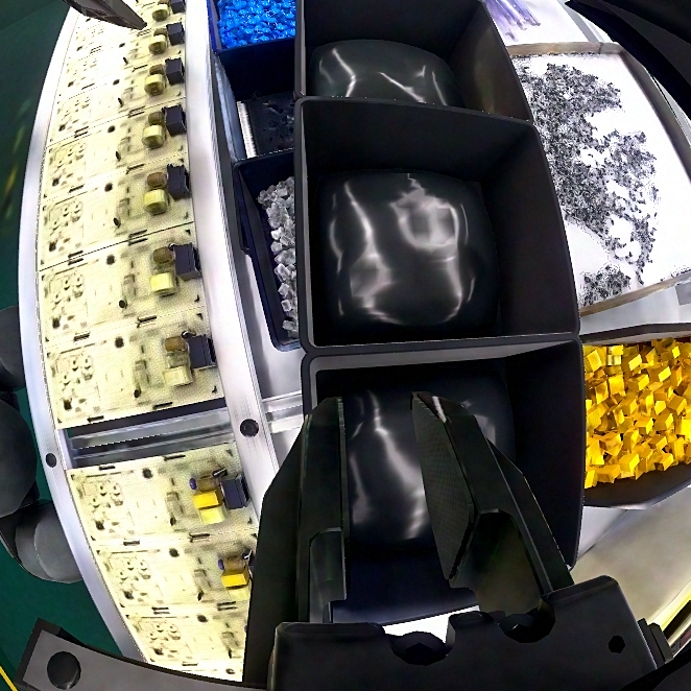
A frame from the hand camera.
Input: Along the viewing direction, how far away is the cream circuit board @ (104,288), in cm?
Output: About 23.9 centimetres.
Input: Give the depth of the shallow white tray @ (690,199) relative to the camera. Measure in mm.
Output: 309 millimetres or so.
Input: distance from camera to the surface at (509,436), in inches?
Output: About 7.1 inches.
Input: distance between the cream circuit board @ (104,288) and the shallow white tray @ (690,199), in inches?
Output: My estimate is 25.7 inches.
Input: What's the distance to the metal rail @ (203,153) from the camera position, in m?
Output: 0.253 metres, roughly.
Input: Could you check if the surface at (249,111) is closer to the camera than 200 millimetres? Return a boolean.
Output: False
